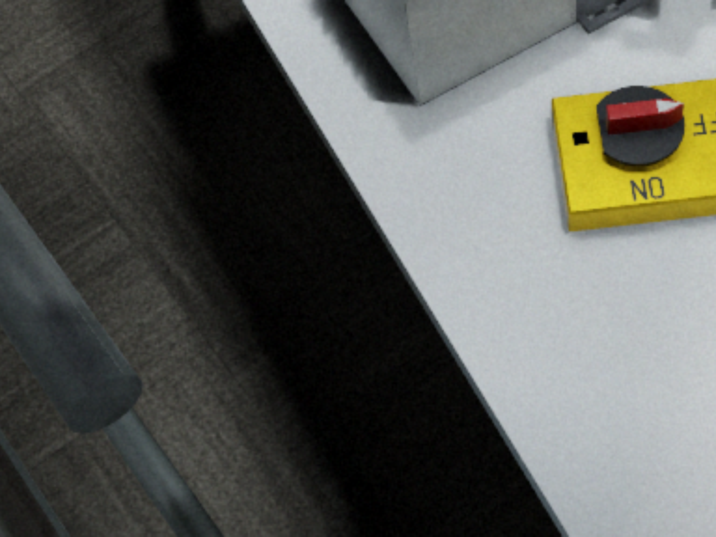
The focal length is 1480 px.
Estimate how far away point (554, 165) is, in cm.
117.5
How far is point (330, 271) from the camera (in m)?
2.003
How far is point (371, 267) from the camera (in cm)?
200.0
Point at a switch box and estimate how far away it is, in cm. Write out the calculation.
Pixel: (638, 142)
Edge pixels: (648, 86), (663, 221)
Size in the image = √((663 - 648)² + (221 - 86)²) = 136 px
Physical size ≈ 10.8 cm
Distance = focal length × physical size / size in the image = 1480 × 10.8 / 136 = 117.5 cm
